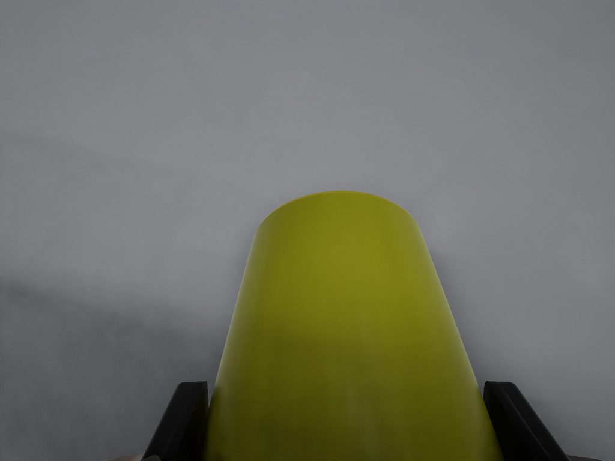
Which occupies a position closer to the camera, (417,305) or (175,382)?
(417,305)

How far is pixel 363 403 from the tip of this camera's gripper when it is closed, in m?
0.044

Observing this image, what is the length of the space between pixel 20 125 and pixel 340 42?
147 mm

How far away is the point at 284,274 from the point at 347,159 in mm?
94

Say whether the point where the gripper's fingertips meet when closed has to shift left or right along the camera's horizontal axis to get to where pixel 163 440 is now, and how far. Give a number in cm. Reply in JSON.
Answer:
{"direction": "left", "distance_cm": 4.0}

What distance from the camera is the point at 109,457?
17.4 centimetres

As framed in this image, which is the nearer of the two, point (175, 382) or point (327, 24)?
point (175, 382)

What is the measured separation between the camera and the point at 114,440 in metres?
0.176

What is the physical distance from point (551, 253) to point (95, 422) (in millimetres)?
176

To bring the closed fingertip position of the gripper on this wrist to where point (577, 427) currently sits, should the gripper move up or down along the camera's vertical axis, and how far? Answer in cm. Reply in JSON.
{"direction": "down", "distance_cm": 2.0}

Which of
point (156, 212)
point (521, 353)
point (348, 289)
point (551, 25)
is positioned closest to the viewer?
point (348, 289)

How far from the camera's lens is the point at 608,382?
0.572 ft

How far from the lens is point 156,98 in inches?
8.92

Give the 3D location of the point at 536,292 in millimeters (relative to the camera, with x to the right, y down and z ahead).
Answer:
(84, 23, 187)

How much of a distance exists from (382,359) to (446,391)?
0.049 feet

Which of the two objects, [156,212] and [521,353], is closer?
[521,353]

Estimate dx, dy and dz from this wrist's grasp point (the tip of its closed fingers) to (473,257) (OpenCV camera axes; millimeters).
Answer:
(53, -35, 51)

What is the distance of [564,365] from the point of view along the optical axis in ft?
0.581

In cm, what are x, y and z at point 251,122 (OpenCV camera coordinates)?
(-2.4, -4.7, 21.9)

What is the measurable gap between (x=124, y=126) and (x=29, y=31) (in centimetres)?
7.7

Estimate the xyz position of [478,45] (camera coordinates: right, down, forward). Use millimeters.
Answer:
(76, -83, 228)

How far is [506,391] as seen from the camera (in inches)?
4.90

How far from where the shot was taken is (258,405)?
0.105m

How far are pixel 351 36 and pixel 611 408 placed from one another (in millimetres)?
181

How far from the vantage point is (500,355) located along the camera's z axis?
179 mm

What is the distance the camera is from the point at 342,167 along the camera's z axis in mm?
209

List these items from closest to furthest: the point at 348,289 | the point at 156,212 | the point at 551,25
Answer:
1. the point at 348,289
2. the point at 156,212
3. the point at 551,25
